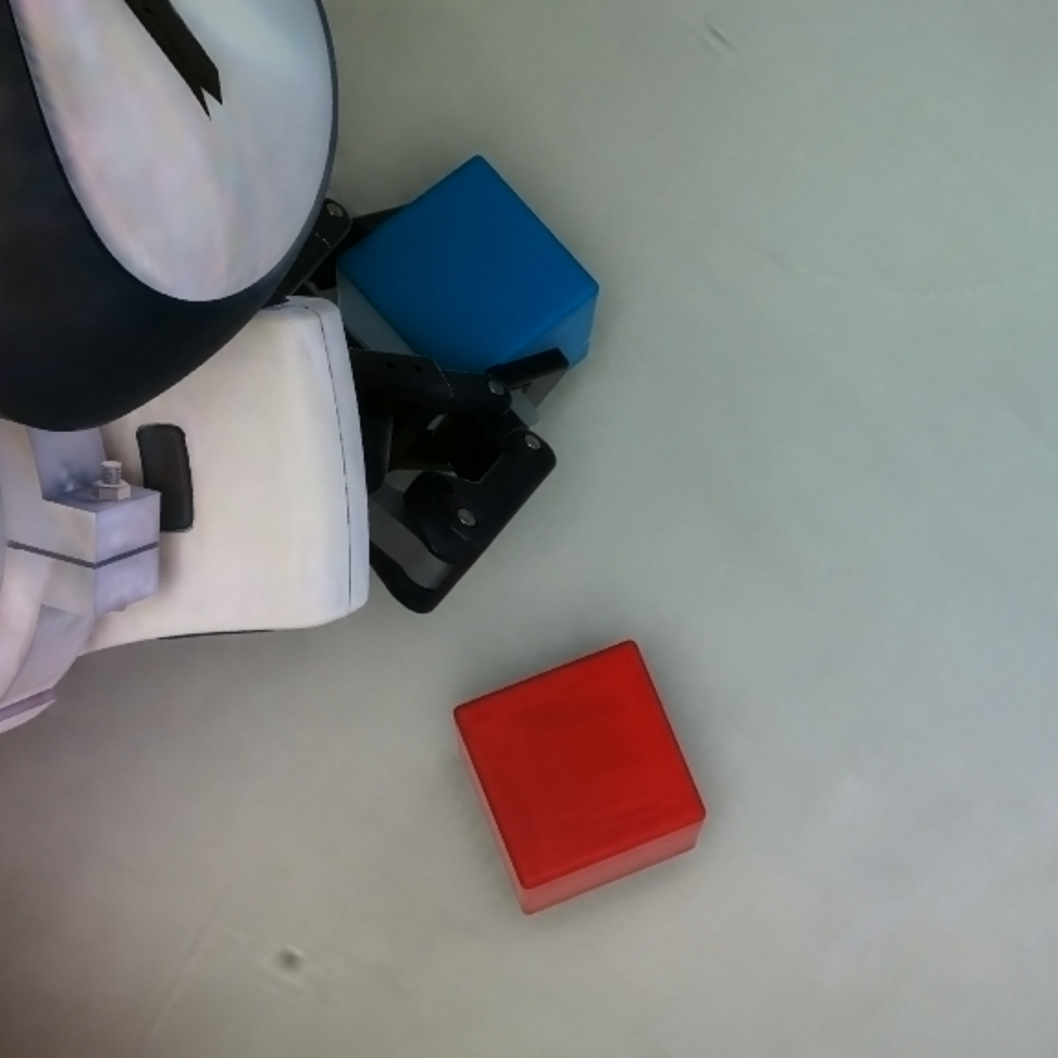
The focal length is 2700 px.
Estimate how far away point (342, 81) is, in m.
0.774
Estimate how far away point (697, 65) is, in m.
0.787
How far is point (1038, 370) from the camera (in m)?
0.772
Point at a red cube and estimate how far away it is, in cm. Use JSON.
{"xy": [610, 798], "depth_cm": 67.4}
